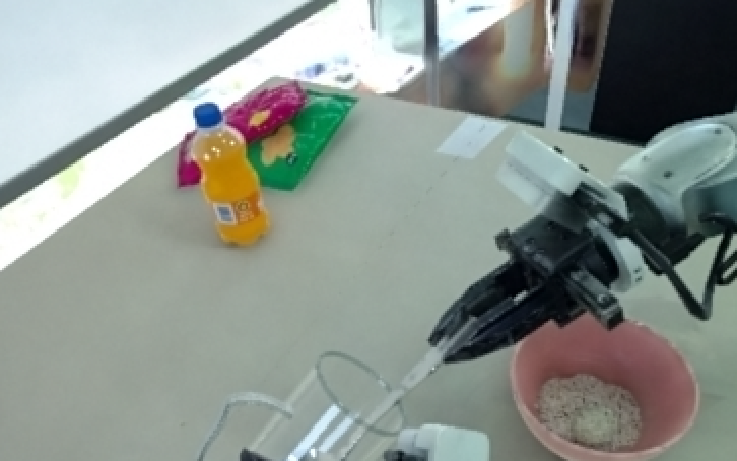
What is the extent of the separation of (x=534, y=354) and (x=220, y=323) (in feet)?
1.024

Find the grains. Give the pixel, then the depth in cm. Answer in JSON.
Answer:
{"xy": [569, 394], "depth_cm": 46.9}

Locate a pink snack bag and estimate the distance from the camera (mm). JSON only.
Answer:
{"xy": [256, 120], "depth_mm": 824}

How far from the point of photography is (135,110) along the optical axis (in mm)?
1012

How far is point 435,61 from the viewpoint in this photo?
1.884m

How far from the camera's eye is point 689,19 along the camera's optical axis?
1.841 meters

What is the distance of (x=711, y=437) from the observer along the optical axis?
1.456 feet

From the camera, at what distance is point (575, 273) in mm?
315

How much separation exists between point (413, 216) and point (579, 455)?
0.362m

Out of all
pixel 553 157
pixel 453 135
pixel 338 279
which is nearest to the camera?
pixel 553 157

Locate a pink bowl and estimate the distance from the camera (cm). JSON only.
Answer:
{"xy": [673, 401], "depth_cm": 43.8}

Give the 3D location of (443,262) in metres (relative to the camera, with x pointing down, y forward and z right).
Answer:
(0.040, 0.632, 0.080)

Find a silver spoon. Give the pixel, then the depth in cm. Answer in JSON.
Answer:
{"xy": [396, 392], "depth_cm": 34.3}

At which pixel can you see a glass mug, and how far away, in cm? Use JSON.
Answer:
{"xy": [340, 447], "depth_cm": 30.2}

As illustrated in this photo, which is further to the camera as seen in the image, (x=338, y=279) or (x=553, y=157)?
(x=338, y=279)

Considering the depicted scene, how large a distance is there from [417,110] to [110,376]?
21.80 inches

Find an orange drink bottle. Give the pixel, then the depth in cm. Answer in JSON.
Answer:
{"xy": [234, 222], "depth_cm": 66.4}

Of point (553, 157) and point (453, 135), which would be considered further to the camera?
point (453, 135)

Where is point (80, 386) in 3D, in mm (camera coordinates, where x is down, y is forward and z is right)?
(154, 550, -278)

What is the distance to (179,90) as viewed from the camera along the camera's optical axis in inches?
42.36

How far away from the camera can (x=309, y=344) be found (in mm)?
562

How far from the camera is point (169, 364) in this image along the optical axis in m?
0.560

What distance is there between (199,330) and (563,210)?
1.371 ft
